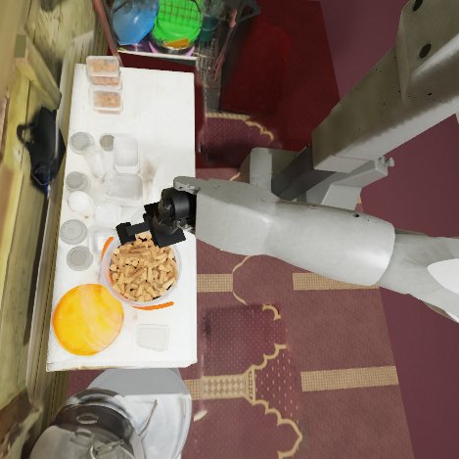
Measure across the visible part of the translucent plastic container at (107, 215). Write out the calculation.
True size ≈ 7.3 cm
Opposite edges: (94, 215), (119, 215)
Size in the image = 119 − 94 = 25 px
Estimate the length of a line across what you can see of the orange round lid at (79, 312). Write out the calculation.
True size ≈ 21.1 cm
Opposite edges: (62, 295), (111, 344)
Size in the image = √((111 − 62)² + (344 − 295)²) = 69 px
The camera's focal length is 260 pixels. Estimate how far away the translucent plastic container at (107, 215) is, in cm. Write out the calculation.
Distance from the camera = focal length × true size ÷ size in the image = 260 × 7.3 ÷ 25 = 75.9 cm
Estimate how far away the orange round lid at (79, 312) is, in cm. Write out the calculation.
Distance from the camera = focal length × true size ÷ size in the image = 260 × 21.1 ÷ 69 = 79.5 cm
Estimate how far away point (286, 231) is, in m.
0.37
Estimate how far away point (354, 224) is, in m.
0.35
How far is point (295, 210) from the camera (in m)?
0.38
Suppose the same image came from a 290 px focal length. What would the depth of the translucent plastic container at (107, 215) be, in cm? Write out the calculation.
Distance from the camera = focal length × true size ÷ size in the image = 290 × 7.3 ÷ 25 = 84.7 cm
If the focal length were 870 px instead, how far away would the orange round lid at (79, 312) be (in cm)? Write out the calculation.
Distance from the camera = focal length × true size ÷ size in the image = 870 × 21.1 ÷ 69 = 266.0 cm
